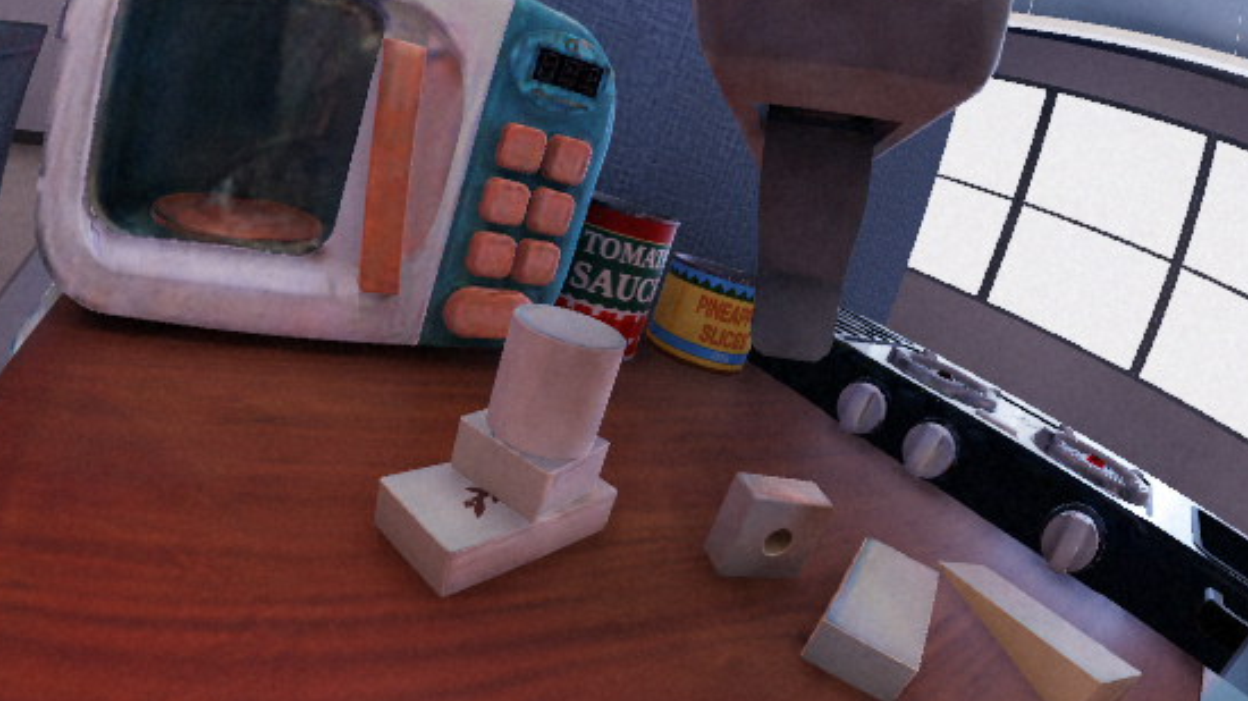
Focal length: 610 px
**What's nearer the camera in this picture, the flat block seen at [454, 513] or the dark toy stove?**
the flat block

**The short wooden cylinder seen at [561, 361] — how wide is it in reality?**
approximately 2.8 centimetres

**What distance is the wooden rectangular block seen at [867, 654] from the camera at?**
approximately 13.5 centimetres

**From the camera's point of view, is the wooden wedge seen at [1067, 670] or the teal toy microwave farther away?**
the teal toy microwave

**How far does the camera sit from the short wooden cylinder seen at [561, 361]?**
approximately 13.5 centimetres

